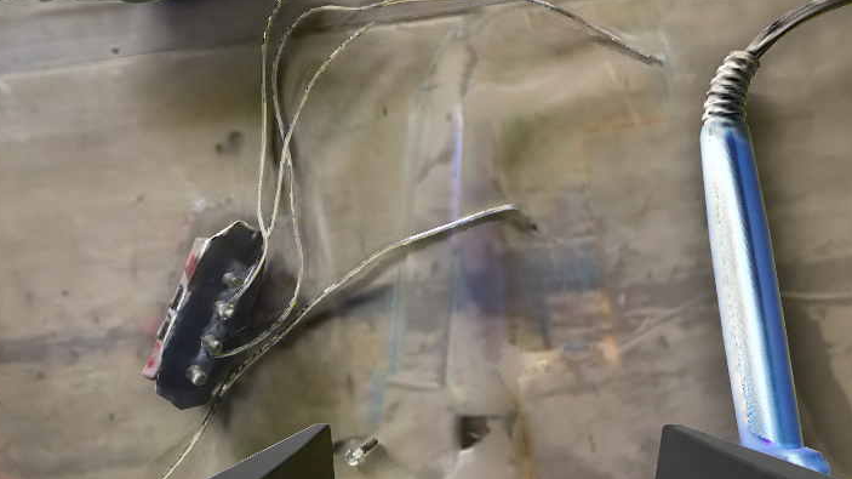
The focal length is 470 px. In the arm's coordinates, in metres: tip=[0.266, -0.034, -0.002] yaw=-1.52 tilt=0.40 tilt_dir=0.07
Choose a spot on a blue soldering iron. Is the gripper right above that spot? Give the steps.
Blue soldering iron: at (767, 392)
Where the gripper would land: (477, 402)
Gap right in the image ~ 0.077 m
Gap up in the image ~ 0.005 m
Image right, in the arm's axes = (cos(yaw), sin(yaw)) = (cos(-1.52), sin(-1.52)) = (0.051, -0.999)
Image up, in the arm's axes = (-sin(yaw), cos(yaw)) = (0.999, 0.051)
Move = gap right * image right + gap up * image up = 0.077 * (0.051, -0.999) + 0.005 * (0.999, 0.051) = (0.009, -0.077) m
Target = tip + move = (0.266, -0.034) + (0.009, -0.077) = (0.275, -0.111) m
Distance to move = sqrt(0.009**2 + (-0.077)**2) = 0.078 m
Lined up (within 0.02 m)? 0.078 >= 0.02, so no
